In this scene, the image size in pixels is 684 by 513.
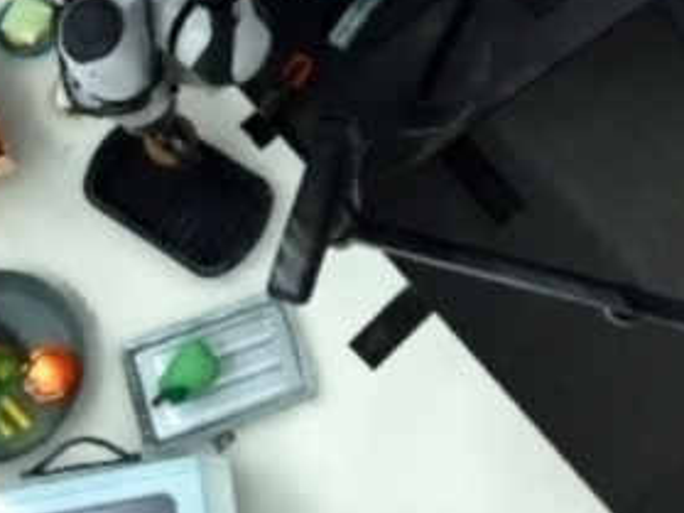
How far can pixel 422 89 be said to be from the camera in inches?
58.00

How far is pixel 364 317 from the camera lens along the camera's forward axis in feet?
4.708

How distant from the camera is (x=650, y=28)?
229.0 cm

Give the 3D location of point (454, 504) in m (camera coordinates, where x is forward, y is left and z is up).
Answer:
(1.377, -0.141, -0.305)

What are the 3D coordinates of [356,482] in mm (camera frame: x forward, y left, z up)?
(1392, -20, -280)

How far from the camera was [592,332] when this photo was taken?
7.107 ft

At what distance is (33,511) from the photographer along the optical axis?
1.214 m

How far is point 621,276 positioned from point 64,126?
1.174 metres

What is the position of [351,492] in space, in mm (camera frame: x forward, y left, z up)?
(1390, -14, -292)

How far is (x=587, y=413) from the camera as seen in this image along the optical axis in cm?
213.5

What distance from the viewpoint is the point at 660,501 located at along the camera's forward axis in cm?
209.0

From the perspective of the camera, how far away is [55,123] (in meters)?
1.528

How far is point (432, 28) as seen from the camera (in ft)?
4.969
